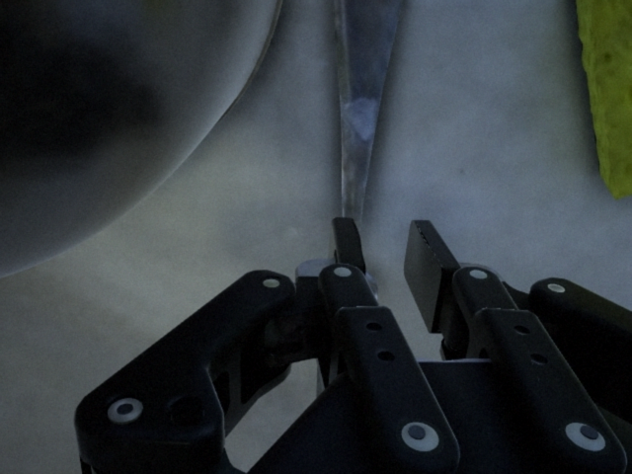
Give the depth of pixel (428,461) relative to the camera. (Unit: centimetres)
7
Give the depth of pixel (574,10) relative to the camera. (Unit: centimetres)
15
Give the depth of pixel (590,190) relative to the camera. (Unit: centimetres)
18
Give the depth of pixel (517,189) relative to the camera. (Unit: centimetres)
19
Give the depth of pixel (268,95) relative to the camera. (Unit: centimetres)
18
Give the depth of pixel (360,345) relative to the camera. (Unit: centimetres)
9
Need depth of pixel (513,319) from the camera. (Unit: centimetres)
10
